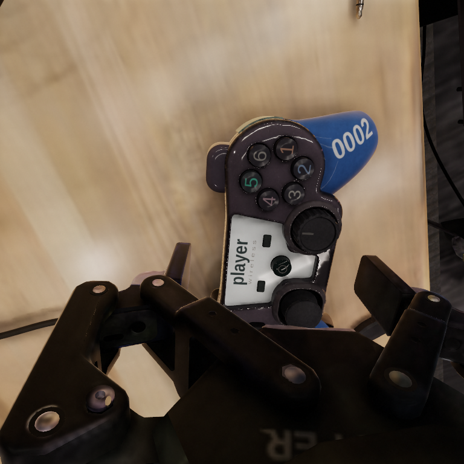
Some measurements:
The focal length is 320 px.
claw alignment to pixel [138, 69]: Left by 6.7 centimeters / up by 9.1 centimeters
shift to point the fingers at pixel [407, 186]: Right by 9.3 centimeters / up by 2.6 centimeters
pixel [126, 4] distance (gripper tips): 13.9 centimeters
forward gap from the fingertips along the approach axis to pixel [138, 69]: 2.3 centimeters
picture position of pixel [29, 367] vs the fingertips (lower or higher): Lower
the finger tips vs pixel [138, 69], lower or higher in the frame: Lower
